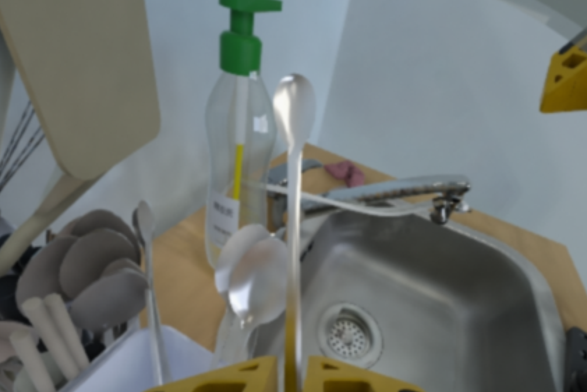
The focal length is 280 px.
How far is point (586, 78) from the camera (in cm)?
18.6
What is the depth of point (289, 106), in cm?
9.3
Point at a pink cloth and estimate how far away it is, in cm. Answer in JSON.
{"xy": [347, 172], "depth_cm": 57.9}
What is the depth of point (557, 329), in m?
0.386
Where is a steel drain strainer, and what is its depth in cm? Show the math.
Position in the image: (345, 331)
Edge pixels: (331, 327), (370, 345)
Apparent size = √((370 − 331)² + (345 − 327)²) = 43 px
Actual size ≈ 7.3 cm
Distance from the camera = focal length × actual size / apparent size = 280 × 7.3 / 43 = 47.5 cm
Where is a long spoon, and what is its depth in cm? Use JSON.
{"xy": [289, 101], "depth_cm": 9.3}
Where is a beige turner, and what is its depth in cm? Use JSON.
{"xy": [96, 92], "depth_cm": 12.9}
